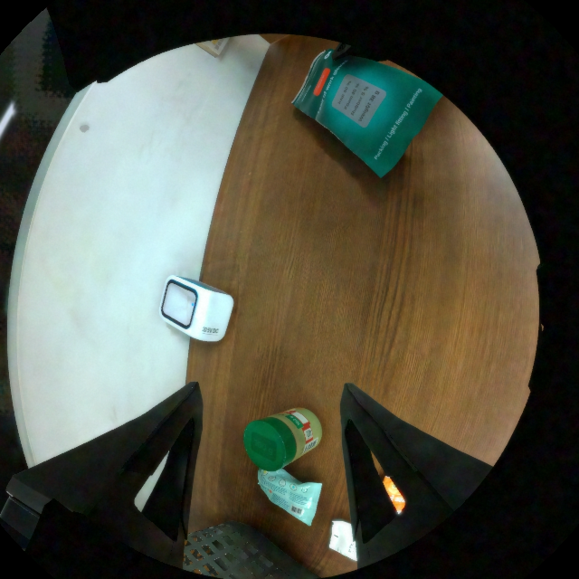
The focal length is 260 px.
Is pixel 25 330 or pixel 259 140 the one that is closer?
pixel 25 330

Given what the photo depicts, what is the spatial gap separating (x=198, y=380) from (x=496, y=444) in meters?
0.52

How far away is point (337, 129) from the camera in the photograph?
314mm

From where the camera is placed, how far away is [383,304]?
286 millimetres

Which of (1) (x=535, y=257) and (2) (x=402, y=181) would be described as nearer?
(1) (x=535, y=257)

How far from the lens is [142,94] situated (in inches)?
13.74

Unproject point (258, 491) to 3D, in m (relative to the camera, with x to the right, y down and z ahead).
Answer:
(-0.055, 0.357, 0.353)

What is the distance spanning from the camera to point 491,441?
0.18 metres

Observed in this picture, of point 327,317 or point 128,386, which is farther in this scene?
point 128,386

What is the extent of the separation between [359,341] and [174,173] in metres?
0.46

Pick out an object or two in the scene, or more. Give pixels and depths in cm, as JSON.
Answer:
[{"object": "barcode scanner", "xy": [184, 305], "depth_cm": 46.4}]

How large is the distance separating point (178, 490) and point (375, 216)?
1.072 ft

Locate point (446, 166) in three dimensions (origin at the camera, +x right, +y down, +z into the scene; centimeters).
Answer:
(19.4, -15.3, 25.1)

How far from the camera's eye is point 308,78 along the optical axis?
36.7 centimetres

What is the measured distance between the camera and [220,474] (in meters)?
0.42

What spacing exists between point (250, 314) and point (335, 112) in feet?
1.13

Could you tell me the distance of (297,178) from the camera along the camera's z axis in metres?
0.40

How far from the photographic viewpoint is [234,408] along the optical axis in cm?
41.2
